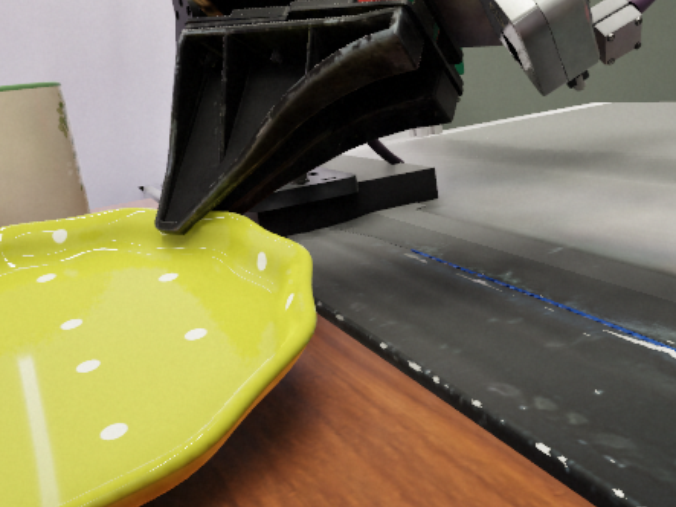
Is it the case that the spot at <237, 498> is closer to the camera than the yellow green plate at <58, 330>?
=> Yes.
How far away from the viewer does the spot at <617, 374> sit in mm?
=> 221 mm.
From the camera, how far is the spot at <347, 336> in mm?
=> 295 mm.
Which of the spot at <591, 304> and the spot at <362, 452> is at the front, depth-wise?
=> The spot at <362, 452>.
